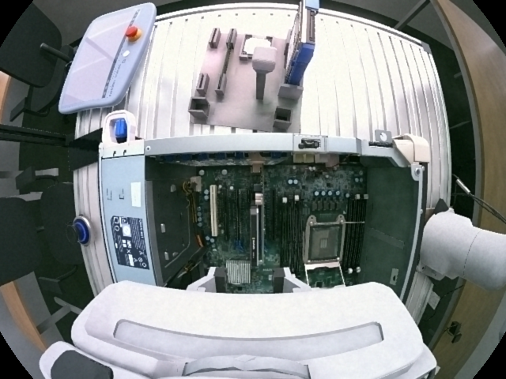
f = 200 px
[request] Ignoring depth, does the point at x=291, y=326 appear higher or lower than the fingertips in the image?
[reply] Lower
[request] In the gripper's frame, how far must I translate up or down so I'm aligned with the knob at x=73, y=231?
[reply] 4.5 centimeters down
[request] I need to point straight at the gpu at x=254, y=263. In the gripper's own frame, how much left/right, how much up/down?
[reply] 0.6 centimeters right, then 4.9 centimeters down
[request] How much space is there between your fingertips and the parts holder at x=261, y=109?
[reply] About 28.5 centimeters
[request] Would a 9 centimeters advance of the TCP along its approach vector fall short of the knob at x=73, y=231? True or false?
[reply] True
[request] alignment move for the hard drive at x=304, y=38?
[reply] 6.6 centimeters right, then 25.2 centimeters up
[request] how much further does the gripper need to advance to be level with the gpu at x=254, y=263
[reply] About 9.9 centimeters
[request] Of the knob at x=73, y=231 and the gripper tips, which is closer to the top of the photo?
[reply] The knob at x=73, y=231
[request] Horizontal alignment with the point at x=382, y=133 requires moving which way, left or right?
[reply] Right
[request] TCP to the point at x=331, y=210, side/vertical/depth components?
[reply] 14.5 centimeters right, then 0.7 centimeters up, then 17.6 centimeters forward
